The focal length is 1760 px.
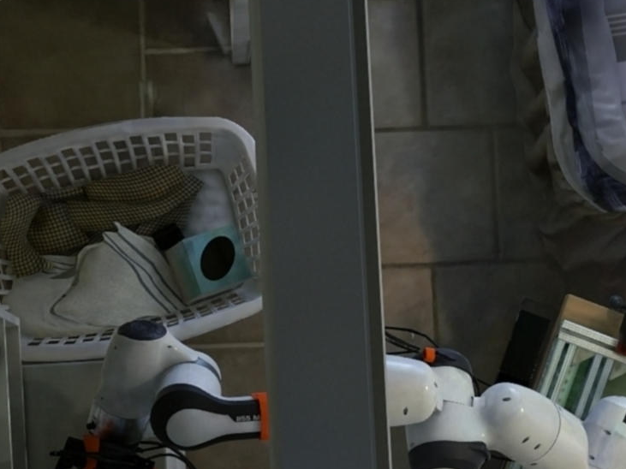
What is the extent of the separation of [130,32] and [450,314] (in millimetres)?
984

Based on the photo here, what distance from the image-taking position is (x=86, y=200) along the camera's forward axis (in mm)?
3582

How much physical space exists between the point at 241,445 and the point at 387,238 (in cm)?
69.2

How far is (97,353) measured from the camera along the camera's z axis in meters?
3.325

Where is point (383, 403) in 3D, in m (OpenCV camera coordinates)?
(0.077, 0.185, 1.925)

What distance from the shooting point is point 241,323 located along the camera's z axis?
3594 mm

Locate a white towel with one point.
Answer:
[104,286]

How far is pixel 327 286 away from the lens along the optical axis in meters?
1.984

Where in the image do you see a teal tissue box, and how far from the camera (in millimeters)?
[193, 272], 3445 millimeters

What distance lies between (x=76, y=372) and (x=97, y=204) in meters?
0.830

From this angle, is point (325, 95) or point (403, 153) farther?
point (403, 153)

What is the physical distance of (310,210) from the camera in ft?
6.537

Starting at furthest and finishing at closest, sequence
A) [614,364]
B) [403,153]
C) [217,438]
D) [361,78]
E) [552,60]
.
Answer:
1. [403,153]
2. [552,60]
3. [614,364]
4. [217,438]
5. [361,78]

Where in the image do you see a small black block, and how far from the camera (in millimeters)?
(163, 234), 3540 millimeters

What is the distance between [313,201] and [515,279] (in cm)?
208.9

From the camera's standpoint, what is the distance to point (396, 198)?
4.031 meters

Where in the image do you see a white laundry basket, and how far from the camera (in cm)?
[209, 199], 361.5 cm

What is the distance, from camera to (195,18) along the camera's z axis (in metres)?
3.655

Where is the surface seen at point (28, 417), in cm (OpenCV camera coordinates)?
(-44.4, 28.6, 275.8)

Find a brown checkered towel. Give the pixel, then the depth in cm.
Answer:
(31, 224), 357.5 cm

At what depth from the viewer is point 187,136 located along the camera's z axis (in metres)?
3.629

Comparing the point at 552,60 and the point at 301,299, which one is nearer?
the point at 301,299
